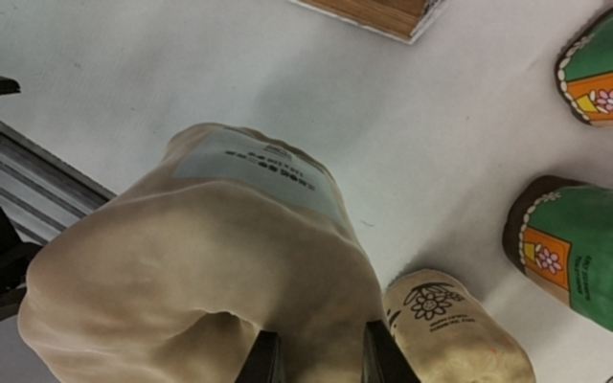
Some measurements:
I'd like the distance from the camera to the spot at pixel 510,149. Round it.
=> 12 in
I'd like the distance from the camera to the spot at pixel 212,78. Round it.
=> 12 in
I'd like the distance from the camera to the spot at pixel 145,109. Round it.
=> 13 in
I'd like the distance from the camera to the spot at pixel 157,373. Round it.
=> 4 in
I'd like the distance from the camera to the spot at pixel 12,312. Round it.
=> 5 in
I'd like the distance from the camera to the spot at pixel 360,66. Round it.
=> 12 in
